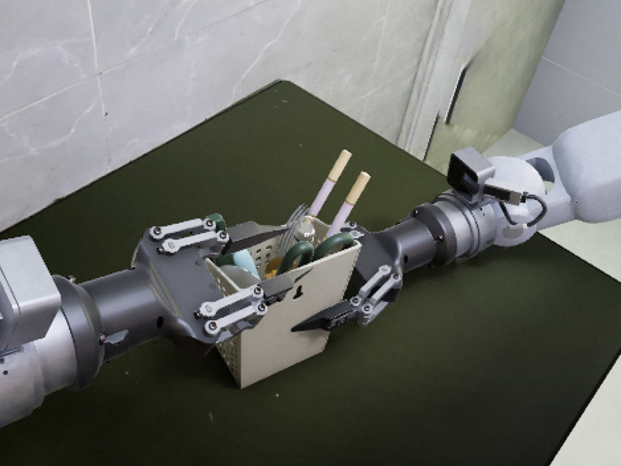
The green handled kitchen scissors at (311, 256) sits 53.5cm from the camera.
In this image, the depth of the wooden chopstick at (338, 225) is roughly 57.8cm.
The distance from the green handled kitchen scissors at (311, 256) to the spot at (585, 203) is 32.1cm.
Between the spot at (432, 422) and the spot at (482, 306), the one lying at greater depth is the spot at (482, 306).
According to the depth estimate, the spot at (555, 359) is 70.9cm from the camera.
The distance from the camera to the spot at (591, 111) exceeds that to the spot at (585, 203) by 135.3cm.
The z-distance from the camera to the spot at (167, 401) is 62.6cm.
